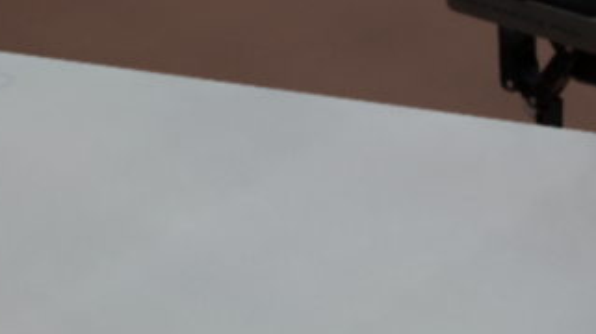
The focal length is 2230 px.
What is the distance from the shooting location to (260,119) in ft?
3.19

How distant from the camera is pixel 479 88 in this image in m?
1.59

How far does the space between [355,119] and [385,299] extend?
0.15 metres

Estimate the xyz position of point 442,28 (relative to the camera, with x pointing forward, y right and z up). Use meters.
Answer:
(1.667, 0.108, 0.103)

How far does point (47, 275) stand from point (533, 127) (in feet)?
0.75

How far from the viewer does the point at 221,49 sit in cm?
165.7

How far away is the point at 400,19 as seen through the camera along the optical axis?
168.3cm

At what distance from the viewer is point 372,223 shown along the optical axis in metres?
0.89

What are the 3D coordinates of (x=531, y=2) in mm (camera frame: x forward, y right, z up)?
(1293, 135, 95)

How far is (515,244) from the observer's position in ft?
2.87

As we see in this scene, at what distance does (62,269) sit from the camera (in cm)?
86.8

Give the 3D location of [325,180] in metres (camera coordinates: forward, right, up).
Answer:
(0.924, 0.012, -0.006)

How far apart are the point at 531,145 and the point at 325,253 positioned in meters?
0.12

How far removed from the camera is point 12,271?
867 mm

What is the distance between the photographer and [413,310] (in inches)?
32.89
